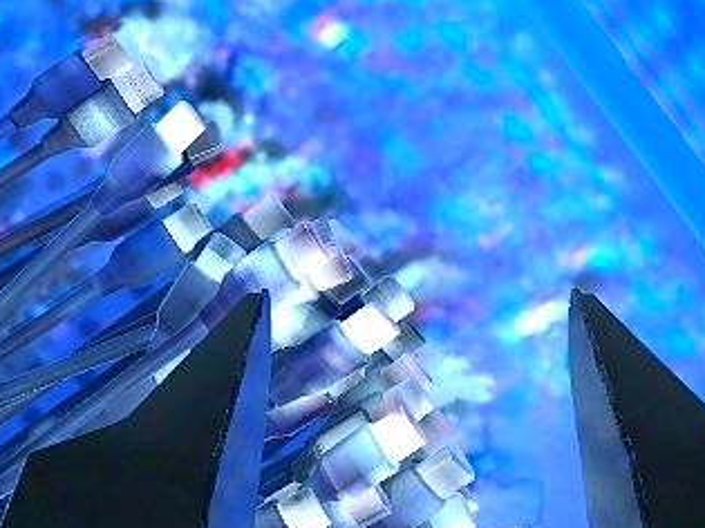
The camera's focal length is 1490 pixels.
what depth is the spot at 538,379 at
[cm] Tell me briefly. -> I'd say 31.4 cm.
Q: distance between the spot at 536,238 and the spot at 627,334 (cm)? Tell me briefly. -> They're about 19.6 cm apart.
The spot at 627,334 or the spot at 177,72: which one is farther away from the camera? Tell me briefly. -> I think the spot at 177,72.
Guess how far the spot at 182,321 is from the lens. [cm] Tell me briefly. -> Around 28.5 cm.
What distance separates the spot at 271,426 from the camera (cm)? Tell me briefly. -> The camera is 28.8 cm from the spot at 271,426.
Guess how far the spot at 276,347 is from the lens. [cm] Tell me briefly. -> It's about 29.3 cm away.
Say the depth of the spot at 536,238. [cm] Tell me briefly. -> Maybe 31.2 cm.
